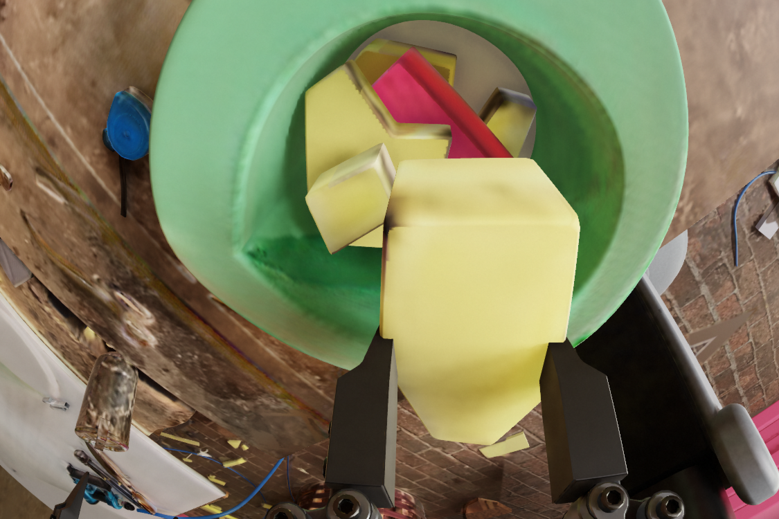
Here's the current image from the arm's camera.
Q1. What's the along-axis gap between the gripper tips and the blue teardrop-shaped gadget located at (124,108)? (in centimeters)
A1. The blue teardrop-shaped gadget located at (124,108): 18.6 cm.

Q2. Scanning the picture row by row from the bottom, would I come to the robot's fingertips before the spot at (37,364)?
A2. No.

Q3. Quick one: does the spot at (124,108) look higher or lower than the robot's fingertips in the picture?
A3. In the picture, the spot at (124,108) appears higher than the robot's fingertips.

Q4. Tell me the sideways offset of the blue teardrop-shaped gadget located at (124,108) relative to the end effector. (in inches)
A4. That's 10.6 in to the left.

